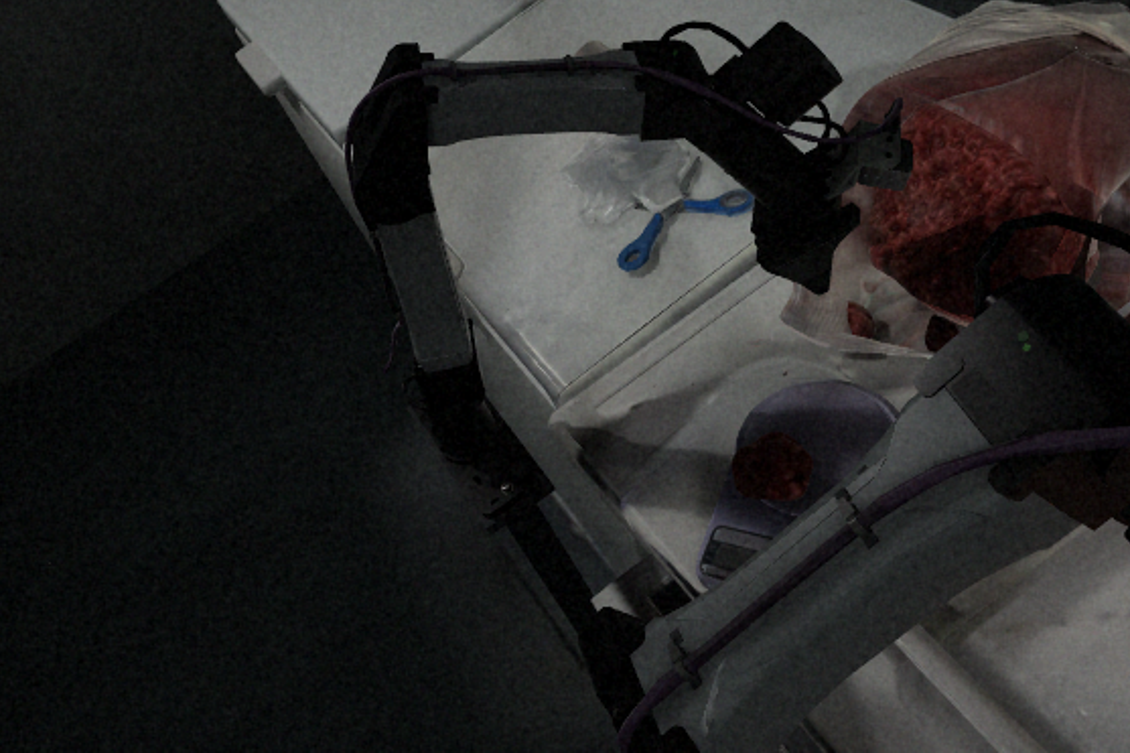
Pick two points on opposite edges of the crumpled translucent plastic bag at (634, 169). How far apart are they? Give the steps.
Actual size ≈ 16.5 cm
Edges: (570, 185), (689, 157)
Apparent size = √((689 - 570)² + (185 - 157)²) = 122 px
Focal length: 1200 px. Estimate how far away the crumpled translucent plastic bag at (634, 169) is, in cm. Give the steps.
Distance = focal length × actual size / apparent size = 1200 × 16.5 / 122 = 162.3 cm
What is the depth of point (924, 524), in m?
0.449
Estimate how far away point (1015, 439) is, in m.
0.428
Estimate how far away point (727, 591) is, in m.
0.501
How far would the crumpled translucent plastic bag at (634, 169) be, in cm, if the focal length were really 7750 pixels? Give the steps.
Distance = focal length × actual size / apparent size = 7750 × 16.5 / 122 = 1048.2 cm
